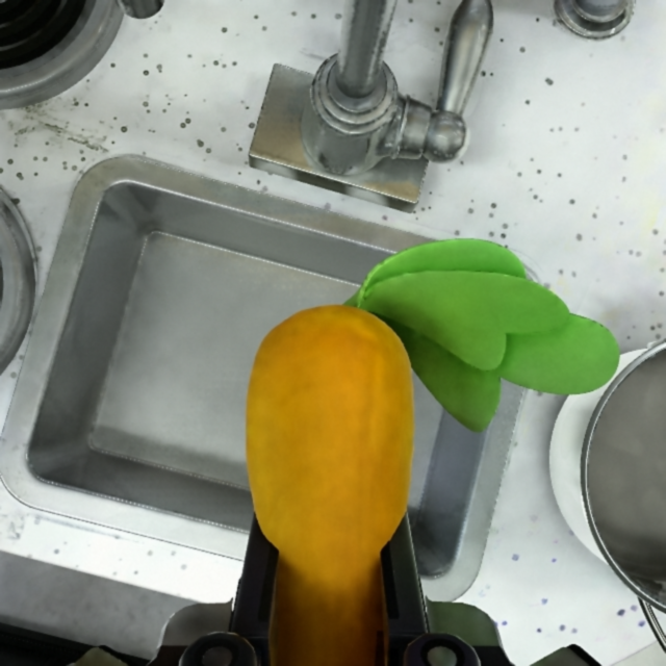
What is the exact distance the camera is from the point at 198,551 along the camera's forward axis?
1.153 ft

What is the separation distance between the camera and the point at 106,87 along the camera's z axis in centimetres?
36.3

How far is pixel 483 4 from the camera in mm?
313

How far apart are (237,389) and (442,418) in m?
0.127

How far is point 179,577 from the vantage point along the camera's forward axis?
35.0cm

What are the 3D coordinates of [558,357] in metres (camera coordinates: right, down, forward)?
(0.053, 0.006, 0.163)

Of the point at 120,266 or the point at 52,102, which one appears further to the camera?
the point at 120,266

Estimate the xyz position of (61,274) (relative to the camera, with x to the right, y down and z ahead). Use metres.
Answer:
(-0.139, -0.030, 0.353)

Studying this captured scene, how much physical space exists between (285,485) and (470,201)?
26.8cm

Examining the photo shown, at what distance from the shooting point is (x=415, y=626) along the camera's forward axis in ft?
0.379

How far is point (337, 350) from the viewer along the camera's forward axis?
0.469 feet

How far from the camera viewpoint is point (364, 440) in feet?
0.446

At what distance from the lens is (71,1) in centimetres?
34.7

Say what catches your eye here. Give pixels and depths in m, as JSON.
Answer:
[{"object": "tap spout", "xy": [360, 54], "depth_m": 0.255}, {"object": "carrot toy", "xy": [303, 378], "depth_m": 0.141}, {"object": "tap lever", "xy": [440, 141], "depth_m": 0.318}]

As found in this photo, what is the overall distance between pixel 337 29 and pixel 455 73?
0.290 feet

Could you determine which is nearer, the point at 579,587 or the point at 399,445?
the point at 399,445

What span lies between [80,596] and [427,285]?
883 mm
